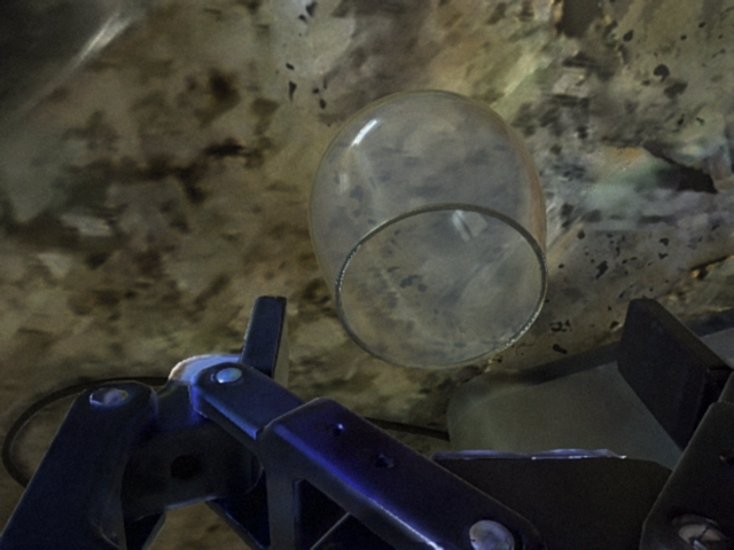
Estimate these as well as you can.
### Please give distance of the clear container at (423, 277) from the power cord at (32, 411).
Approximately 9.3 inches.

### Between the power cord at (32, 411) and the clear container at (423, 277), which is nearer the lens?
The clear container, it seems.

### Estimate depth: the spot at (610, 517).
3.3 inches or so.

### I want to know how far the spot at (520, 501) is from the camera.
The depth is 3.4 inches.

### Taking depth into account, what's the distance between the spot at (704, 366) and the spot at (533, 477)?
Close to 2.2 inches.

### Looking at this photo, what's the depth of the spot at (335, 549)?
About 3.1 inches from the camera.

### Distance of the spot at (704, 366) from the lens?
About 4.9 inches from the camera.

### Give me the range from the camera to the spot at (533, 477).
Roughly 3.6 inches from the viewpoint.

